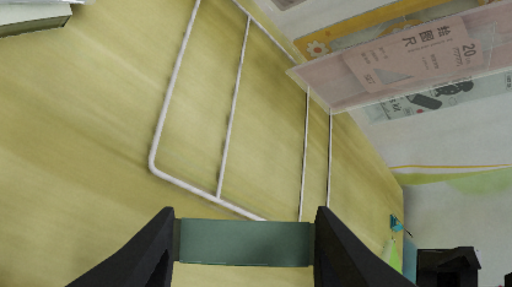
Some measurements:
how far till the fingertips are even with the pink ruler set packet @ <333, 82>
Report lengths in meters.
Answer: 0.181 m
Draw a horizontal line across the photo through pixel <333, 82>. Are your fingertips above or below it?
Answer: Below
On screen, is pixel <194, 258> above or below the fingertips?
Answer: Below
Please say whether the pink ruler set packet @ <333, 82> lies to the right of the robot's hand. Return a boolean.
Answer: True
